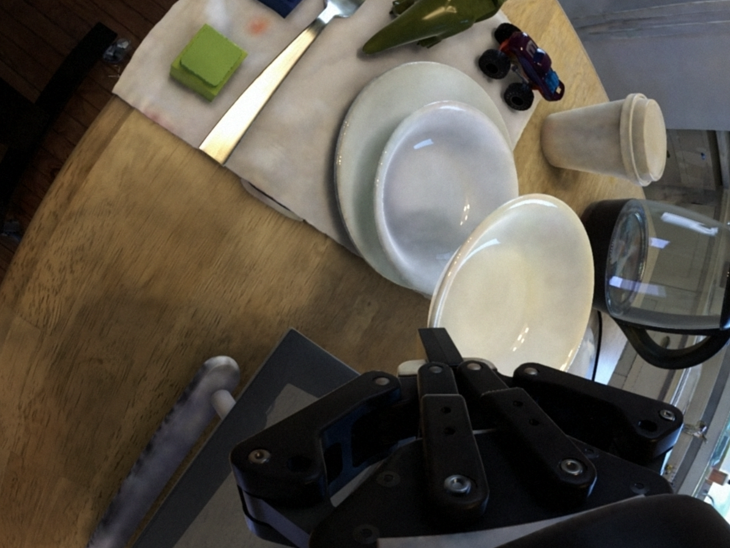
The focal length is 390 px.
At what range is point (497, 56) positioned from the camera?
0.904ft

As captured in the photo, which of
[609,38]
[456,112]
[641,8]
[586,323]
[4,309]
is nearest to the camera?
[4,309]

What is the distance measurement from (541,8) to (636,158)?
21.1 cm

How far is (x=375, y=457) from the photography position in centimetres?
11.4

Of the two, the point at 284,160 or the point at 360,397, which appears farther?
the point at 284,160

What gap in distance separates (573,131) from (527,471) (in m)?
0.349

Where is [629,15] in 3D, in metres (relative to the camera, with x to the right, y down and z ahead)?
(0.831, -0.813, 0.834)

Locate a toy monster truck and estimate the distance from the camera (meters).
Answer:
(522, 58), 0.273 meters

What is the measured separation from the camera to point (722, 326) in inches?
11.43

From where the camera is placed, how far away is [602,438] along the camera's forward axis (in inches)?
4.13

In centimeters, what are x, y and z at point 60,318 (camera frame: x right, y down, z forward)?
(-18.1, 2.7, 18.2)

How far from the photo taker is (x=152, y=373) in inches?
8.57

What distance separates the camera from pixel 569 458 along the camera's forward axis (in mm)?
70

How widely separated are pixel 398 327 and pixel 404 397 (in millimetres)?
196

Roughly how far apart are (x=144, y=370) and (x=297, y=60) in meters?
0.217

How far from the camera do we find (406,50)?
0.856 ft

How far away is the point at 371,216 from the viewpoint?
262mm

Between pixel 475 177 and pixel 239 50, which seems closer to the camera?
pixel 239 50

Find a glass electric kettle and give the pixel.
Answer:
[697,269]
